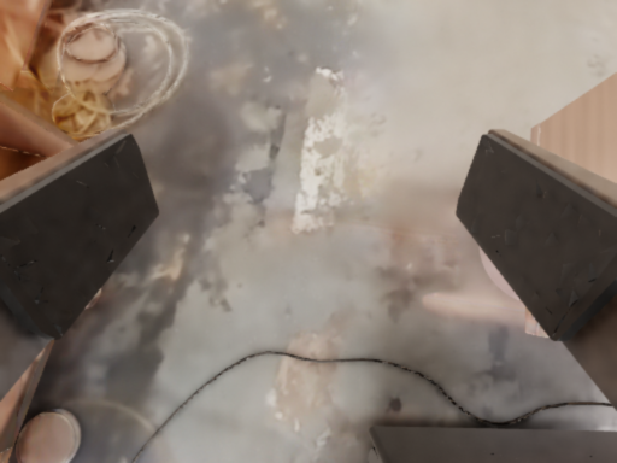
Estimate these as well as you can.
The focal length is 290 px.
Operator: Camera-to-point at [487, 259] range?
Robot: around 27.4 inches
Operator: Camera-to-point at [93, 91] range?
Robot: around 30.8 inches
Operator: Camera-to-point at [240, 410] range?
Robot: around 25.5 inches
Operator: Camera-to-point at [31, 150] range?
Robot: around 21.7 inches
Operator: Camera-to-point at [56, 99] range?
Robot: around 31.3 inches
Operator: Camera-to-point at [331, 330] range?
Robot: around 26.9 inches
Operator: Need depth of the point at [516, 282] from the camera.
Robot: around 2.4 inches
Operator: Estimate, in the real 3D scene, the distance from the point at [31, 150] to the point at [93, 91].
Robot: around 12.9 inches
